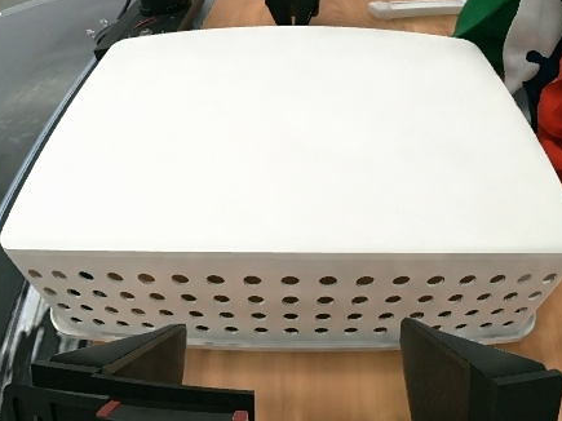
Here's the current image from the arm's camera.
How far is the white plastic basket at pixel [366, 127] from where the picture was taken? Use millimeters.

Maybe 179 mm.

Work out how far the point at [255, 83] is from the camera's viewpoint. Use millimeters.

Around 205 mm.

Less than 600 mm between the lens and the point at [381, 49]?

yes

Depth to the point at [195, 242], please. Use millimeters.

The point at [195, 242] sits about 140 mm away.

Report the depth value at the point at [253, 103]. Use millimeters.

It's roughly 192 mm from the lens.

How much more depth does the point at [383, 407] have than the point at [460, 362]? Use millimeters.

Close to 77 mm.

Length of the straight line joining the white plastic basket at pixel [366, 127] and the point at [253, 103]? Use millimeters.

roughly 57 mm

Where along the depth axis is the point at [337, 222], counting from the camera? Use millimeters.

I'd estimate 144 mm.

